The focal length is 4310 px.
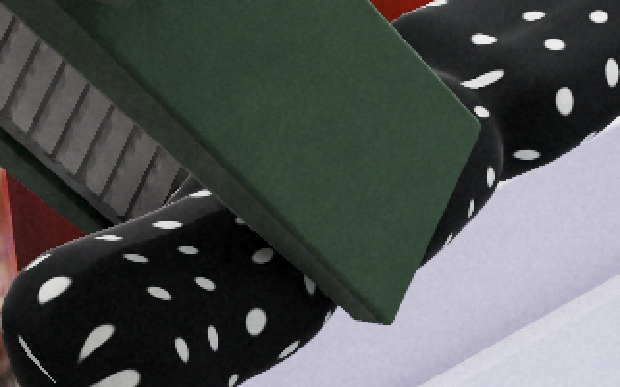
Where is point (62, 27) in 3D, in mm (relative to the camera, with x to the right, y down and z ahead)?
(-22, -15, 385)

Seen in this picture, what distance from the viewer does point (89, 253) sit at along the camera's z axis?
415 mm

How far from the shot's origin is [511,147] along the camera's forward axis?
1.471 ft

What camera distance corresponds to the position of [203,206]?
42.3 cm

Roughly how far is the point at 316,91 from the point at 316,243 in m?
0.015

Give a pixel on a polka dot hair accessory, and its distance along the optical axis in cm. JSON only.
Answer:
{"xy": [162, 276], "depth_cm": 41.0}

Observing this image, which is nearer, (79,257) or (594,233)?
(79,257)

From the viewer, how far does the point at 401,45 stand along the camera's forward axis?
0.419 metres

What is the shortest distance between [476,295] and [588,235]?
2.3 cm

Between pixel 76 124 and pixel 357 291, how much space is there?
33mm

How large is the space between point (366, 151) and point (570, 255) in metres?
0.151

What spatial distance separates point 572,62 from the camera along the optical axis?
44.9cm

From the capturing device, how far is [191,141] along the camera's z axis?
1.307 feet

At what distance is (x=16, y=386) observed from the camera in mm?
634

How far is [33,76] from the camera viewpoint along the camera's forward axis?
0.420 metres

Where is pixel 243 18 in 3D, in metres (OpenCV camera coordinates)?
(-0.006, -0.016, 0.399)
